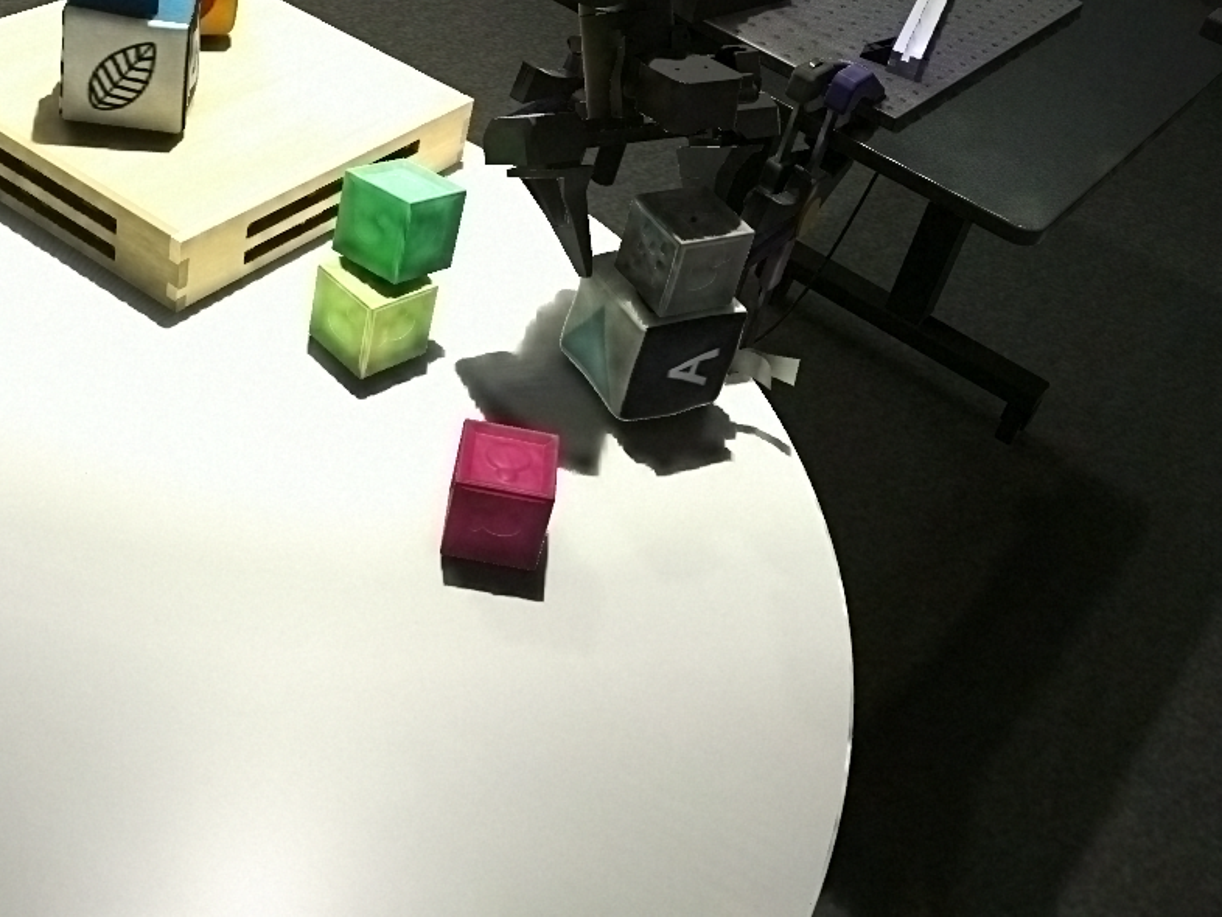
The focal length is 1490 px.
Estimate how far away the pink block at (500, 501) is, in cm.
80.5
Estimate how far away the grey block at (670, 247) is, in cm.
88.9
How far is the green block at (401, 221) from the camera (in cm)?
91.6
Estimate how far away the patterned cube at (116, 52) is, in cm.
91.8
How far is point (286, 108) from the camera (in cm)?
105.2
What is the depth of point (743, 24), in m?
1.304
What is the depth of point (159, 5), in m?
0.958
